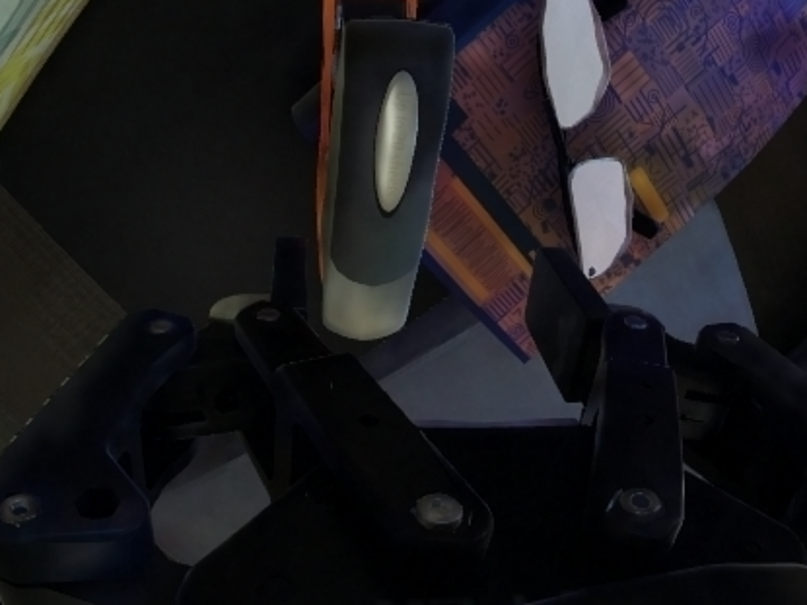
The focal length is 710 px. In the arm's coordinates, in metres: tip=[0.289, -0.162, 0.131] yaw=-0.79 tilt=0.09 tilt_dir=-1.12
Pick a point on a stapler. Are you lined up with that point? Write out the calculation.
Stapler: at (364, 183)
Going straight down, the gripper lands at: (390, 212)
Error right in the image ≈ -0.009 m
Error up in the image ≈ 0.008 m
Image right, in the arm's axes = (cos(yaw), sin(yaw)) = (cos(-0.79), sin(-0.79)) = (0.704, -0.710)
Image up, in the arm's axes = (-sin(yaw), cos(yaw)) = (0.710, 0.704)
Move = error right · image right + error up · image up = -0.009 · (0.704, -0.710) + 0.008 · (0.710, 0.704) = (-0.001, 0.012) m
Goal = tip + move = (0.289, -0.162) + (-0.001, 0.012) = (0.288, -0.150) m
Length of the move = √((-0.001)² + 0.012²) = 0.012 m
Lined up (within 0.02 m)? 0.012 < 0.02, so yes
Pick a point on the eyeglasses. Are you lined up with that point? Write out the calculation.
Eyeglasses: at (588, 195)
Going straight down, the gripper lands at: (390, 212)
Error right in the image ≈ 0.097 m
Error up in the image ≈ -0.016 m, ignoring height (the point only appears above the landing spot because of the viewpoint)
Image right, in the arm's axes = (cos(yaw), sin(yaw)) = (cos(-0.79), sin(-0.79)) = (0.704, -0.710)
Image up, in the arm's axes = (-sin(yaw), cos(yaw)) = (0.710, 0.704)
Move = error right · image right + error up · image up = 0.097 · (0.704, -0.710) + (-0.016) · (0.710, 0.704) = (0.057, -0.080) m
Goal = tip + move = (0.289, -0.162) + (0.057, -0.080) = (0.346, -0.242) m
Length of the move = √(0.057² + (-0.080)²) = 0.098 m
Lined up (within 0.02 m)? 0.098 ≥ 0.02, so no
